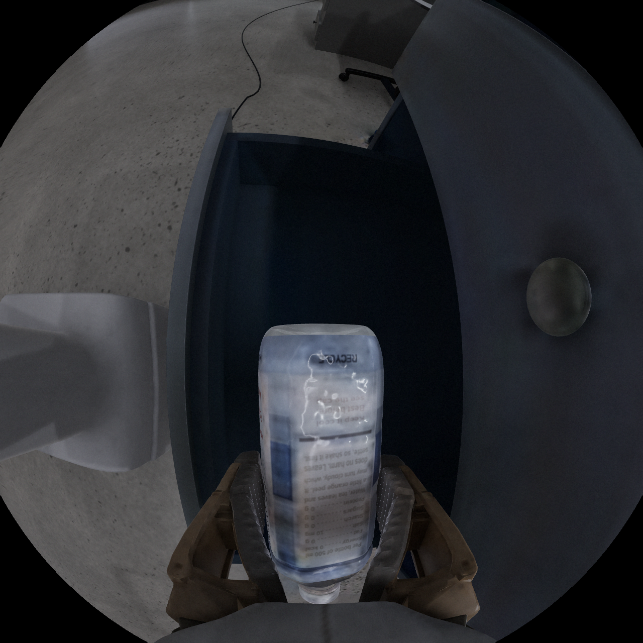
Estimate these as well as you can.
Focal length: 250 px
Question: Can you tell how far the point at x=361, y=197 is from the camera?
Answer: 39.1 cm

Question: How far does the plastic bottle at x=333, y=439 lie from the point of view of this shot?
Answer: 9.8 cm

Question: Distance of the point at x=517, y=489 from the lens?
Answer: 8.0 cm

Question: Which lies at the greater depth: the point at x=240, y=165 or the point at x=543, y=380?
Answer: The point at x=240, y=165

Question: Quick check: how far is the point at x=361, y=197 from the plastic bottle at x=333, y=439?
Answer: 39.8 cm

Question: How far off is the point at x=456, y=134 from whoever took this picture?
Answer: 12.5 cm

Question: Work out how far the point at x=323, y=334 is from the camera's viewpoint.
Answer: 10.4 cm

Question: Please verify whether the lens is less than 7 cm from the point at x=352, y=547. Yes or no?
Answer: No

